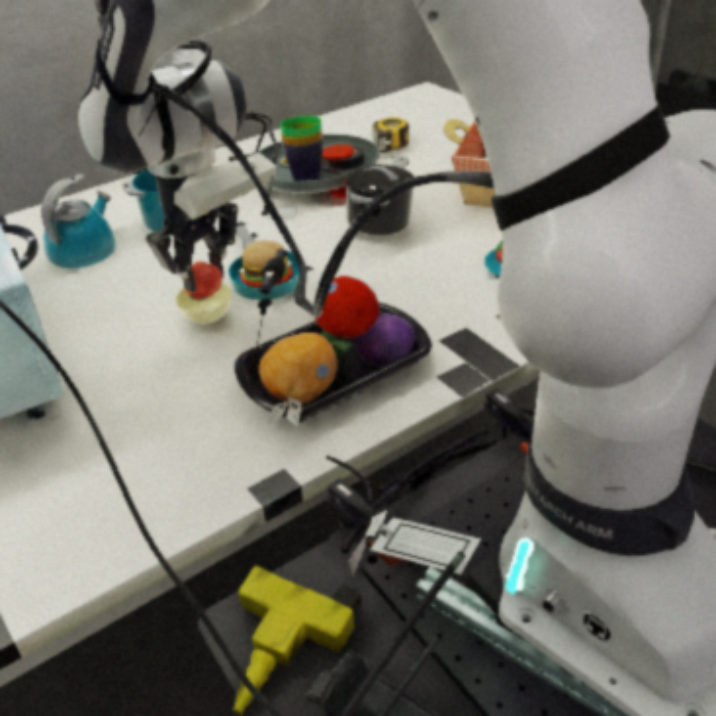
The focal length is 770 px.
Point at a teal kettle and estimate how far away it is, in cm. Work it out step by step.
Location: (65, 245)
Opposite edges: (43, 226), (105, 217)
Apparent span = sqrt((105 - 43)**2 + (226 - 217)**2) = 63 px
True span ~ 10.3 cm
Distance = focal length * true span / apparent span = 770 * 10.3 / 63 = 125.9 cm
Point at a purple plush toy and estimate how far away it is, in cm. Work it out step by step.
Location: (368, 347)
Opposite edges: (364, 360), (408, 323)
Apparent span = sqrt((408 - 364)**2 + (360 - 323)**2) = 57 px
True span ~ 7.6 cm
Distance = focal length * true span / apparent span = 770 * 7.6 / 57 = 102.7 cm
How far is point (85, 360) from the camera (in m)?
1.08
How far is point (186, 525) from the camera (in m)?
0.83
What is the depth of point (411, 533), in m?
0.75
